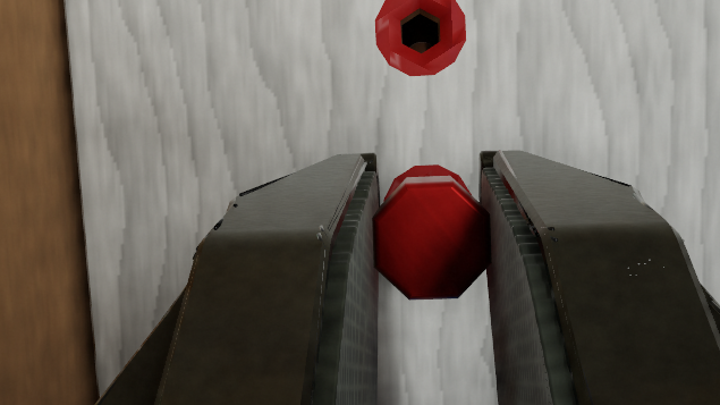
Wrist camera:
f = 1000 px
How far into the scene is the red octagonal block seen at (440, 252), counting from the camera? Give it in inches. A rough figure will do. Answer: approx. 3 inches
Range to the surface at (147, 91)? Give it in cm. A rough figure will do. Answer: approx. 11 centimeters
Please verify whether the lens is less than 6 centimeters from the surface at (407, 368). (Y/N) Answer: N
